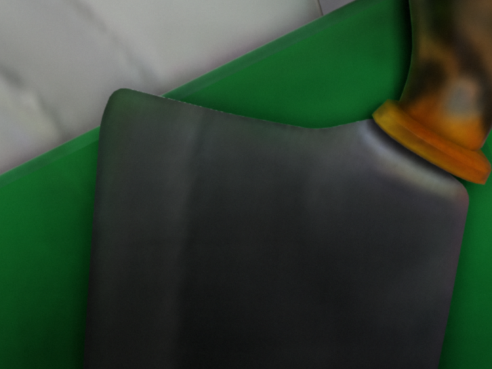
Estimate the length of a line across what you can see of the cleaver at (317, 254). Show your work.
Real size ≈ 8.8 cm
Opposite edges: (94, 202), (453, 287)
Apparent size = √((453 − 94)² + (287 − 202)²) = 369 px
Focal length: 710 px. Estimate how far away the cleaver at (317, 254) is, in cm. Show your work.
Depth = focal length × real size / apparent size = 710 × 8.8 / 369 = 16.9 cm
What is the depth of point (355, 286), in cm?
17.2
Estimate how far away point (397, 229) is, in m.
0.167
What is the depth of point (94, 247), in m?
0.174
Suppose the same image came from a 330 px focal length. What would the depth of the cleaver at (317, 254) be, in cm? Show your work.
Depth = focal length × real size / apparent size = 330 × 8.8 / 369 = 7.9 cm
